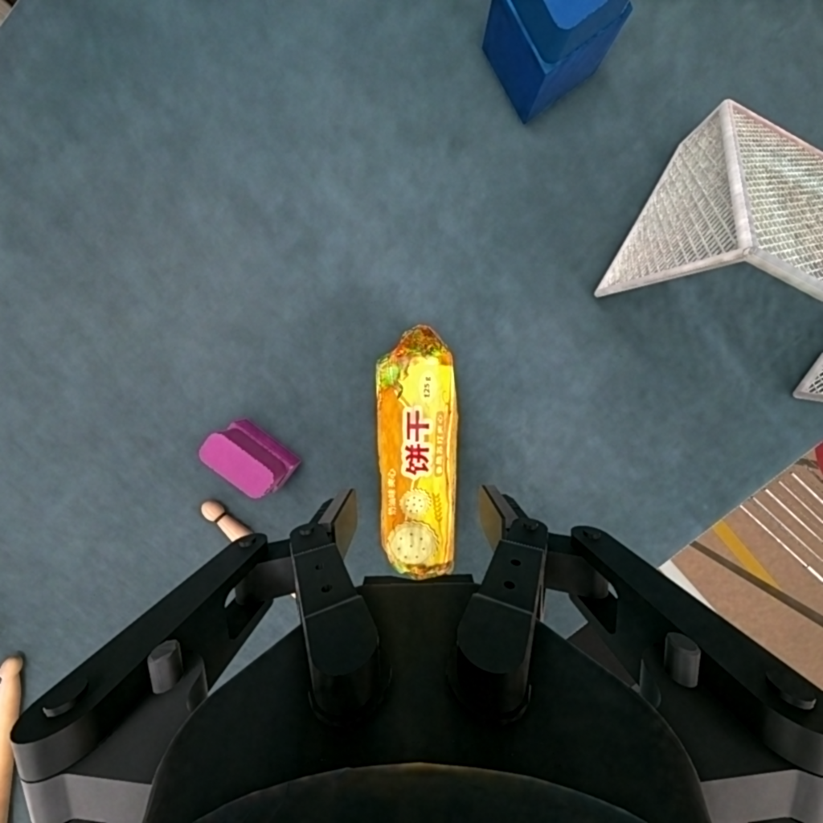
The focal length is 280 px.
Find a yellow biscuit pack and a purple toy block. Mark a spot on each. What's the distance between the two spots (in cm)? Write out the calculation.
Yellow biscuit pack: pixel (412, 436), depth ≈ 19.4 cm
Purple toy block: pixel (243, 446), depth ≈ 21.9 cm
Difference across the image ≈ 13.2 cm
Depth difference = 21.9 − 19.4 = 2.5 cm
Distance = √(difference across the image² + depth difference²) = √(13.2² + 2.5²) = 13.4 cm
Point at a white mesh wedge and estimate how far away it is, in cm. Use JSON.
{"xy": [790, 214], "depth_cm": 15.0}
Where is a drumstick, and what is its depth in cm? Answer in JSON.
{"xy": [212, 513], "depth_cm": 25.0}
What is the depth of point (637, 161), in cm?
22.1
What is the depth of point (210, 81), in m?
0.218
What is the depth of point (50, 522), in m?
0.268
